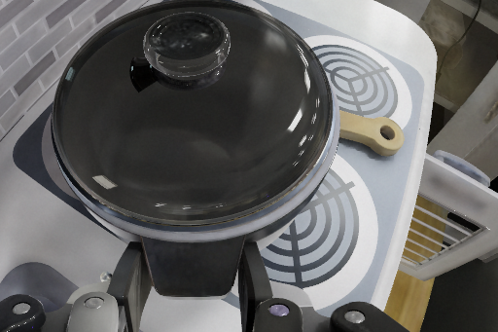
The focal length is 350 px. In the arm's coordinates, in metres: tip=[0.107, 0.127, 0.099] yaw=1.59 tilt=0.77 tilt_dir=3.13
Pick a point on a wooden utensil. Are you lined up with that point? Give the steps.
Wooden utensil: at (356, 129)
Where the gripper would land if lowered straight down: (196, 290)
Error right in the picture ≈ 0.108 m
Error up in the picture ≈ 0.105 m
Picture right, in the arm's axes = (cos(yaw), sin(yaw)) = (cos(1.59), sin(1.59)) = (-0.019, 1.000)
Picture up, in the arm's axes = (-sin(yaw), cos(yaw)) = (-1.000, -0.019)
Move = error right × picture right + error up × picture up = 0.108 × (-0.019, 1.000) + 0.105 × (-1.000, -0.019) = (-0.107, 0.106) m
New position = tip + move = (0.107, 0.127) + (-0.107, 0.106) = (0.000, 0.233) m
Distance to move = √((-0.107)² + 0.106²) = 0.151 m
Lined up (within 0.02 m)? 0.151 ≥ 0.02, so no
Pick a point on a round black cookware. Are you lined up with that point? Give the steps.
Round black cookware: at (237, 92)
Where the gripper would land if lowered straight down: (196, 290)
Error right in the picture ≈ 0.015 m
Error up in the picture ≈ 0.052 m
Picture right, in the arm's axes = (cos(yaw), sin(yaw)) = (cos(1.59), sin(1.59)) = (-0.019, 1.000)
Picture up, in the arm's axes = (-sin(yaw), cos(yaw)) = (-1.000, -0.019)
Move = error right × picture right + error up × picture up = 0.015 × (-0.019, 1.000) + 0.052 × (-1.000, -0.019) = (-0.052, 0.014) m
New position = tip + move = (0.107, 0.127) + (-0.052, 0.014) = (0.055, 0.141) m
Distance to move = √((-0.052)² + 0.014²) = 0.054 m
Lined up (within 0.02 m)? 0.054 ≥ 0.02, so no
